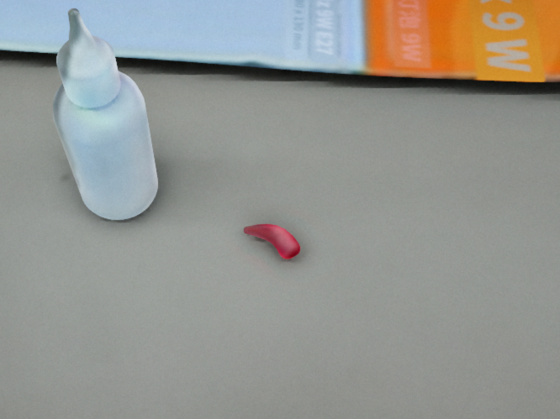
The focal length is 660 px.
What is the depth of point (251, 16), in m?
0.31
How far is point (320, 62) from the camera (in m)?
0.30
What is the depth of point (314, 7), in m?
0.31
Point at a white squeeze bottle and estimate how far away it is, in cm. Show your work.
Location: (102, 149)
Endpoints: (67, 157), (150, 138)
Apparent size = √((150 - 67)² + (157 - 138)²) = 85 px
Physical size ≈ 3.1 cm
Depth = focal length · physical size / apparent size = 660 · 3.1 / 85 = 24.1 cm
